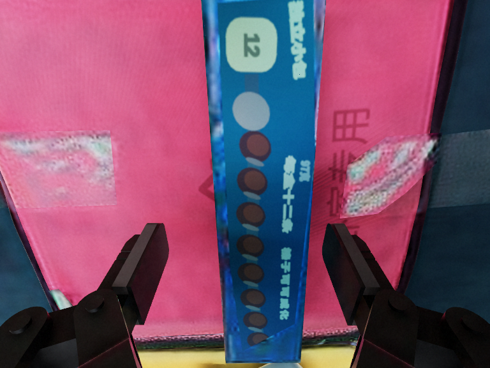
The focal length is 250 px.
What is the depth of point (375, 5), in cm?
13.7
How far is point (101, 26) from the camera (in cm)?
14.2
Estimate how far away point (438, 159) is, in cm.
17.0
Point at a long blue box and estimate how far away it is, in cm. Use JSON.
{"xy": [263, 86], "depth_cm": 10.7}
